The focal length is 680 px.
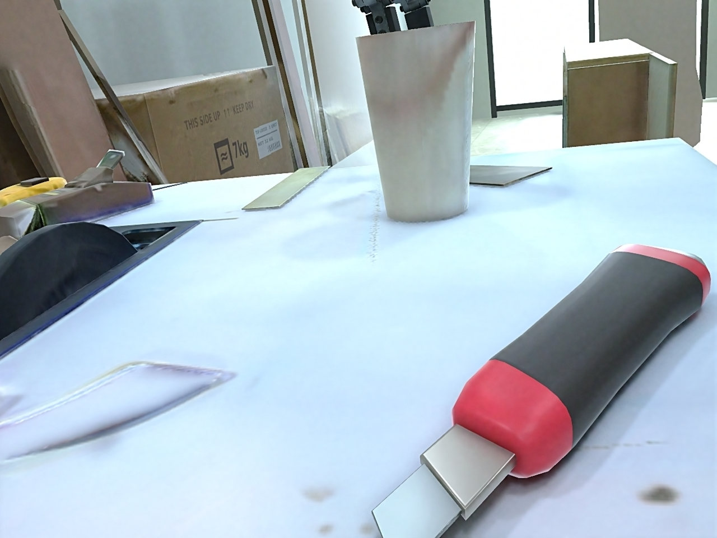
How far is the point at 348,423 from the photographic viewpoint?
0.224 metres

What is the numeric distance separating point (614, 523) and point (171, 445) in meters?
0.138

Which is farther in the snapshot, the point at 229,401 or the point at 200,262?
the point at 200,262

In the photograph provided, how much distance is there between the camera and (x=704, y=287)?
257 millimetres

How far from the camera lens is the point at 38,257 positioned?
1.243 ft

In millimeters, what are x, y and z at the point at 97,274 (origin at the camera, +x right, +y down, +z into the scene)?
(-163, 4, 425)

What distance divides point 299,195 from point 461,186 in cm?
17.2

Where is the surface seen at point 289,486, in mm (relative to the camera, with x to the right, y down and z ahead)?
(-20, 63, 197)

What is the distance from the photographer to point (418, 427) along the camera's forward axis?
0.217 metres

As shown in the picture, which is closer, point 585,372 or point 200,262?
point 585,372

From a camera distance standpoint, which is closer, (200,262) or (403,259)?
(403,259)

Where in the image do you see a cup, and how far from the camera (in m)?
[429, 177], 0.429 m

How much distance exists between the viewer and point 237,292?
1.183 feet

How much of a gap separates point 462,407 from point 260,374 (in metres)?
0.102

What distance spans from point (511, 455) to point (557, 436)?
1.4 centimetres

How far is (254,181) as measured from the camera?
65.2 centimetres

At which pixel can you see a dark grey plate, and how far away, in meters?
(492,177), 0.525 meters

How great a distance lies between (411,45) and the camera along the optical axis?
15.71 inches

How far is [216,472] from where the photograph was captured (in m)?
0.208
